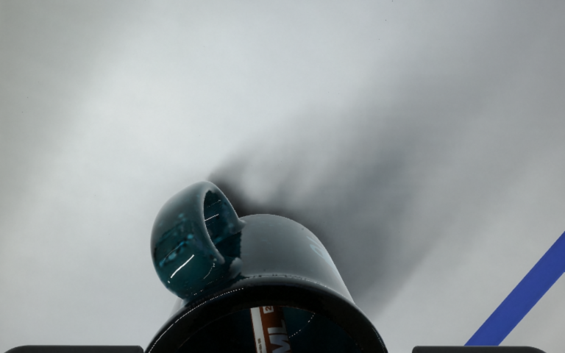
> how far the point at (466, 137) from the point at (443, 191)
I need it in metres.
0.038 metres
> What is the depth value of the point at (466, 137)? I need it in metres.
0.210 metres
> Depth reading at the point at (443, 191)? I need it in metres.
0.216 metres
